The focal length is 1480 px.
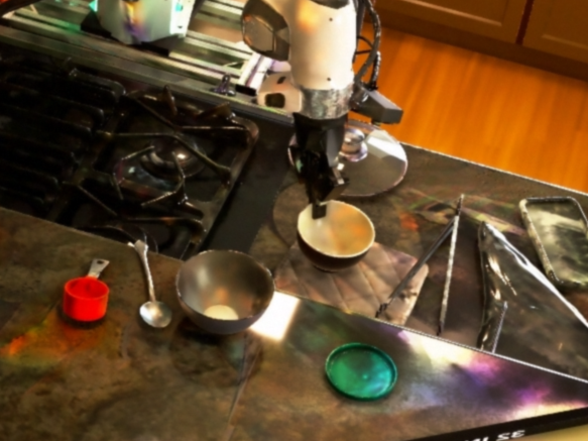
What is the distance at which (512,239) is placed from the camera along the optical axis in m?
2.289

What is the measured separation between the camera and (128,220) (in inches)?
84.01

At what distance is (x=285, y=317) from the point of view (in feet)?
6.156

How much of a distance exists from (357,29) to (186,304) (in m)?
1.037

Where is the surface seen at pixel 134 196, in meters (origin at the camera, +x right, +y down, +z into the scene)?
(-0.240, -0.036, 2.231)

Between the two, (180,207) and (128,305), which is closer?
(128,305)

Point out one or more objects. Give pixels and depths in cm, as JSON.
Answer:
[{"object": "green lid", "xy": [354, 365], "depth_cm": 182.8}, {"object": "stove grate", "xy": [103, 118], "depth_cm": 232.4}]

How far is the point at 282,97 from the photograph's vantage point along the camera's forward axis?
204.1 cm

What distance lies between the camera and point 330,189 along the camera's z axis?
208.3 cm

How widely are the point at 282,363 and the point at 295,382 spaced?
1.30 inches

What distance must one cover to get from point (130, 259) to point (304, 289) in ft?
1.059

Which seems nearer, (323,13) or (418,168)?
(323,13)

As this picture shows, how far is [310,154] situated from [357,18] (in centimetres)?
62.5

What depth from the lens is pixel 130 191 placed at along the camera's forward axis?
7.309 ft

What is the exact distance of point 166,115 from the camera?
7.910 feet

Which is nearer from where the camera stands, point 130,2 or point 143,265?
point 143,265

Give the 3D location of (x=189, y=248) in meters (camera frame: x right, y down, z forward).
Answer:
(-0.152, 0.041, 2.146)

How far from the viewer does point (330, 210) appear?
217.2 cm
